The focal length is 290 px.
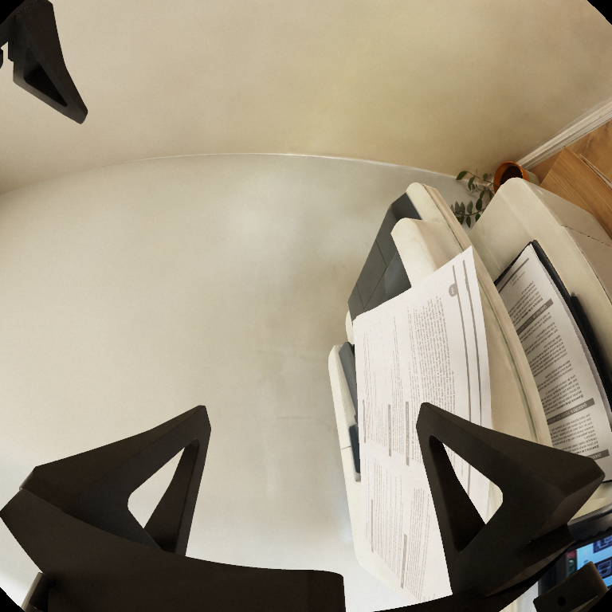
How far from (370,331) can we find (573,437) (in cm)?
22.6

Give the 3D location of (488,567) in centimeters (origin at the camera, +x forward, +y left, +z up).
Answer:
(4.4, -5.1, -7.3)

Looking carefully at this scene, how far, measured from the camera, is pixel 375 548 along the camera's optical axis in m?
0.24

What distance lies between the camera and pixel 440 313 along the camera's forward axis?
174 mm

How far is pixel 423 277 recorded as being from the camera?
0.20 m

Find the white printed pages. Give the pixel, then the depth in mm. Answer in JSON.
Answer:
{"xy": [591, 365], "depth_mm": 134}

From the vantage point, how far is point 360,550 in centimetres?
28.2

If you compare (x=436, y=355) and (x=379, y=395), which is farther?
(x=379, y=395)

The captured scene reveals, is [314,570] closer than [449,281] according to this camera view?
Yes

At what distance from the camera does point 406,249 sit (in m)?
0.22

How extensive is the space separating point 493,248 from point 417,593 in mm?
341

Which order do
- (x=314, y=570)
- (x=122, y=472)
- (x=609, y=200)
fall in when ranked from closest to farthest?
(x=314, y=570)
(x=122, y=472)
(x=609, y=200)

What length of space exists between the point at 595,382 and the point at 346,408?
1.022 ft

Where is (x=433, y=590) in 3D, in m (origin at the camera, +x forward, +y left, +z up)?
(0.127, -0.098, -0.220)

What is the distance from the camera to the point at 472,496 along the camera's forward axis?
0.12 m

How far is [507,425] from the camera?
128mm

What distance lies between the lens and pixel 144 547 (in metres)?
0.03

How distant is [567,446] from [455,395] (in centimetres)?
13.5
